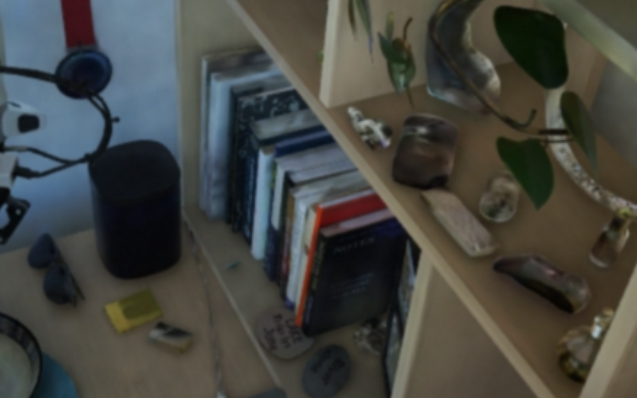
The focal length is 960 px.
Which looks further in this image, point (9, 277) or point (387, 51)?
point (9, 277)

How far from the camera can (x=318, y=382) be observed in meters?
1.249

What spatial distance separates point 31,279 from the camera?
4.521 ft

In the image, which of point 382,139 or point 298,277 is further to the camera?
point 298,277

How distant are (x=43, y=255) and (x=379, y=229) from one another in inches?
20.05

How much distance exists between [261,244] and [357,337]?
0.207m

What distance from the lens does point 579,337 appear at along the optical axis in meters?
0.689

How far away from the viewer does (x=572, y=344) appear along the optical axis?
68.9cm

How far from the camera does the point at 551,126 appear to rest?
867 millimetres

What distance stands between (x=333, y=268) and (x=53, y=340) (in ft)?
1.313

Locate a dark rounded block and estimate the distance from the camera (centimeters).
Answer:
(419, 150), 85.1 centimeters

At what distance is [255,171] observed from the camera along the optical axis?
1331mm

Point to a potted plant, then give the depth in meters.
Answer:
(524, 158), 0.597 meters

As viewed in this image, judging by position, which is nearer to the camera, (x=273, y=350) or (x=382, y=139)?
(x=382, y=139)

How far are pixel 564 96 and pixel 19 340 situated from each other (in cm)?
87.0

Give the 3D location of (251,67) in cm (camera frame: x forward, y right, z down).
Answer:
(132.6, -9.3, -18.1)

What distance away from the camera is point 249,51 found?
52.12 inches

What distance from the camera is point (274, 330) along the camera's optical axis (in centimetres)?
131.1

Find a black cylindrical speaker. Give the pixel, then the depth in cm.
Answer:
(127, 223), 131.1 cm

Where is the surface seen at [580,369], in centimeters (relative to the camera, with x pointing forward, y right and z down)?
(68.3, 18.6, 12.1)

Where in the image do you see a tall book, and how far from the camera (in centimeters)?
[217,159], 138.9 centimeters
